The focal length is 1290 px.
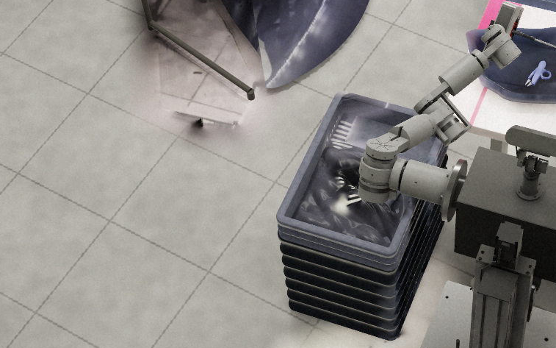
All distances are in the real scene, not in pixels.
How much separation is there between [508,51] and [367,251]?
31.06 inches

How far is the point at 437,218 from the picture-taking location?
14.803ft

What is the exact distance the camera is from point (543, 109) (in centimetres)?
398.9

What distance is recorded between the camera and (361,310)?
432.0cm

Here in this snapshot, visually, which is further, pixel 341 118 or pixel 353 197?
pixel 341 118

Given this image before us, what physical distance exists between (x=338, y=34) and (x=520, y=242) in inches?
88.77

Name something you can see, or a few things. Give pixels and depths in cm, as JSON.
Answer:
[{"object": "purple thread snips", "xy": [541, 68], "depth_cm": 406.5}, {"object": "blue-grey plastic basket", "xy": [363, 112], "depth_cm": 436.0}]

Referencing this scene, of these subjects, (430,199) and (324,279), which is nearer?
(430,199)

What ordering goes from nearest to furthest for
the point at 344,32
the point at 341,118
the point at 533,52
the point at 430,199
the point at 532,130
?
the point at 532,130
the point at 430,199
the point at 533,52
the point at 341,118
the point at 344,32

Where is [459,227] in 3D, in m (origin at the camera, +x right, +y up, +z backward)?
(0.465, -0.137, -3.292)

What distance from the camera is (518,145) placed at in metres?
3.091

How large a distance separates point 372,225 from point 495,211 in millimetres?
960

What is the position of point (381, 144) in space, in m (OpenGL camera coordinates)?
(0.271, 0.077, -3.362)

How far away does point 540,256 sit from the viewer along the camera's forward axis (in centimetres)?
324.6

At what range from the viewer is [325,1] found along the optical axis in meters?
5.225

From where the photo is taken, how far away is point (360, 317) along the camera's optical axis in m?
4.380

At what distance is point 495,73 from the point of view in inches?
160.65

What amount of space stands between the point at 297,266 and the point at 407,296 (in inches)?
16.74
